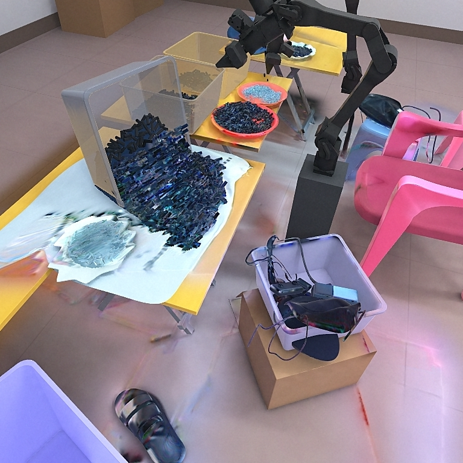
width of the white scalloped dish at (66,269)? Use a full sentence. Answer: The white scalloped dish at (66,269) is approximately 200 mm in width.
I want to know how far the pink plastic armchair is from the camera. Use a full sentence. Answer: The range from the camera to the pink plastic armchair is 1265 mm.
